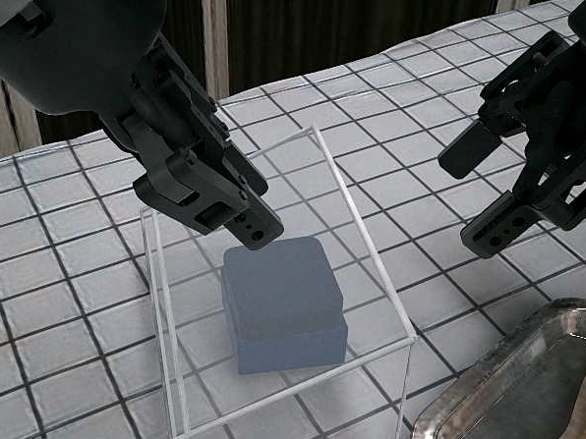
Give me the depth of the spot at pixel 464,212. Answer in inches. A rough figure will do. Answer in a sentence. -> The estimated depth of the spot at pixel 464,212 from the camera is 24 inches.
Let me know the depth of the spot at pixel 12,438. Answer in inches. A rough figure will do. Answer in a sentence. -> The distance from the camera to the spot at pixel 12,438 is 17 inches.
What is the true 3D distance from the spot at pixel 442,34 to the spot at pixel 12,438 in inches? A rough figure will do. Answer in a sentence. -> From the spot at pixel 442,34 to the spot at pixel 12,438 it is 24 inches.
Is the spot at pixel 524,71 or is the spot at pixel 442,34 the farther one from the camera? Answer in a sentence. -> Ranking the spot at pixel 524,71 and the spot at pixel 442,34 by depth, the farther comes out as the spot at pixel 442,34.
Could you estimate how far the spot at pixel 537,9 is from the camera in inches? A rough figure will do. Answer in a sentence. -> Relative to the camera, the spot at pixel 537,9 sits at a depth of 34 inches.
Which is further into the scene, the spot at pixel 450,30 or the spot at pixel 202,75? Answer in a sentence. -> Comparing the spot at pixel 450,30 with the spot at pixel 202,75, the object at greater depth is the spot at pixel 202,75.
Compute the norm of the vector from the spot at pixel 464,212 to the spot at pixel 537,9. Answer in inches. A rough figure will do. Answer in a sentence. -> Measured point to point, the spot at pixel 464,212 and the spot at pixel 537,9 are 15 inches apart.
